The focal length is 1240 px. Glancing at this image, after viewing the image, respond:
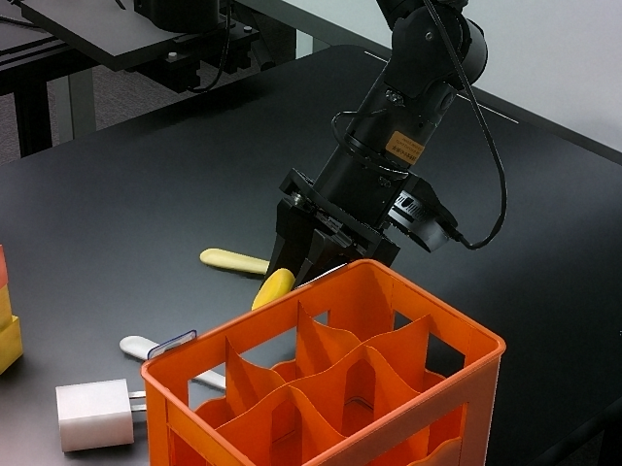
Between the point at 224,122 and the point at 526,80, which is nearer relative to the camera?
the point at 224,122

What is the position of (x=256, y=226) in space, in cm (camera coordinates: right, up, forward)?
(-5.0, 0.6, 111.9)

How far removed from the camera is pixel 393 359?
810 mm

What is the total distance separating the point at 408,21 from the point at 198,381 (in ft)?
1.02

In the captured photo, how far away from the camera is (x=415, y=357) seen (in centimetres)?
82.8

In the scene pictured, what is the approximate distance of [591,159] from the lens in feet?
4.08

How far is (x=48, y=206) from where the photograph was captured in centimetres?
113.8

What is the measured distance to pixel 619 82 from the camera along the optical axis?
1.38m

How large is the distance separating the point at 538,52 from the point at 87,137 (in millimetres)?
536

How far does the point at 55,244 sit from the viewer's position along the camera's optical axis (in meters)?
1.09

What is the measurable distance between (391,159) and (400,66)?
6.8 cm

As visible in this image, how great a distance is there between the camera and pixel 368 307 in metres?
0.87

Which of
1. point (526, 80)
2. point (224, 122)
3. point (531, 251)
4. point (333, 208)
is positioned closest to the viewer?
point (333, 208)

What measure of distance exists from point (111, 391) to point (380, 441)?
24.2 centimetres

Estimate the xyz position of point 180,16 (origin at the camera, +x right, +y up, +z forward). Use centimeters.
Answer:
(-13.7, 22.6, 129.3)

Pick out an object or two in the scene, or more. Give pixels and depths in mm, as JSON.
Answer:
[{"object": "orange container", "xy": [372, 355], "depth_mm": 775}, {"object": "white charger plug", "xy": [82, 411], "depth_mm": 859}]

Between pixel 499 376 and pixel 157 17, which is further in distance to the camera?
pixel 157 17

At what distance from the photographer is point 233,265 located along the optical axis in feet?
3.46
